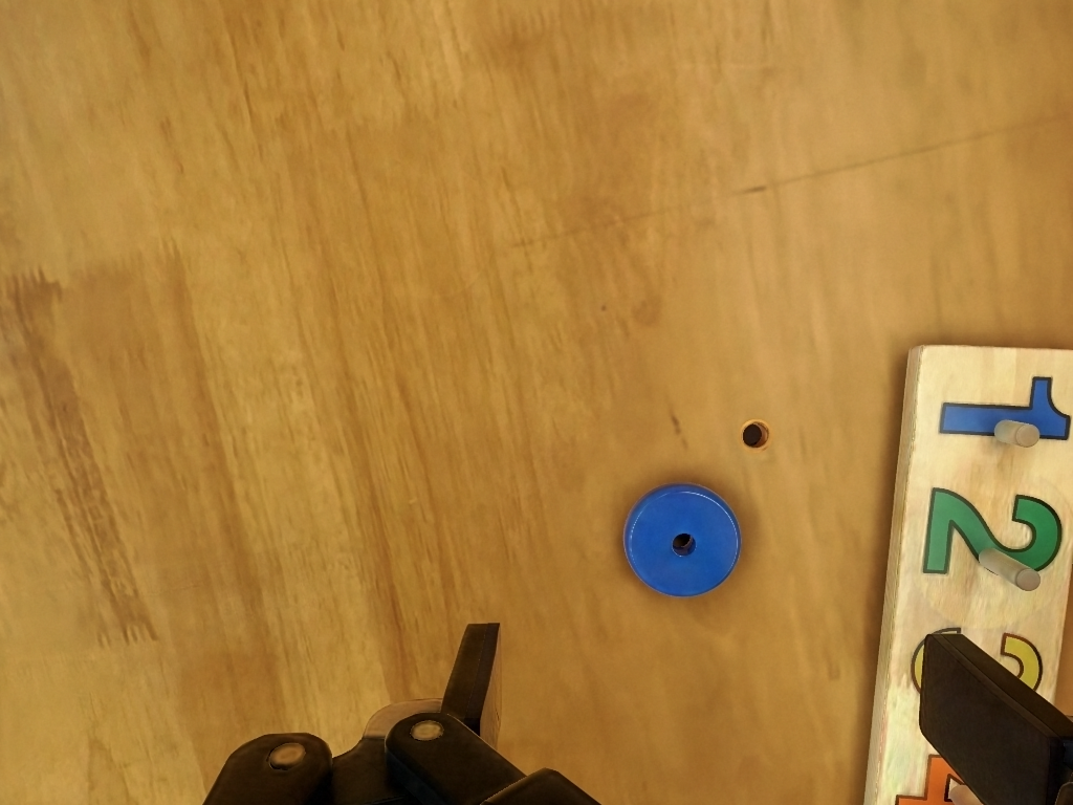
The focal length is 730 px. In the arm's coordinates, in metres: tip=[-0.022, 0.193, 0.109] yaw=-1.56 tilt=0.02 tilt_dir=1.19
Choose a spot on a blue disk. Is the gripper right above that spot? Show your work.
Blue disk: pixel (717, 524)
Going straight down, the gripper lands at: (658, 541)
Gap right in the image ≈ 0.019 m
Gap up in the image ≈ 0.006 m
Image right, in the arm's axes = (cos(yaw), sin(yaw)) = (cos(-1.56), sin(-1.56)) = (0.011, -1.000)
Image up, in the arm's axes = (-sin(yaw), cos(yaw)) = (1.000, 0.011)
Move = gap right × image right + gap up × image up = 0.019 × (0.011, -1.000) + 0.006 × (1.000, 0.011) = (0.006, -0.019) m
Goal = tip + move = (-0.022, 0.193) + (0.006, -0.019) = (-0.016, 0.174) m
Distance to move = √(0.006² + (-0.019)²) = 0.01992 m
Lined up (within 0.02 m)? 0.01992 < 0.02, so yes
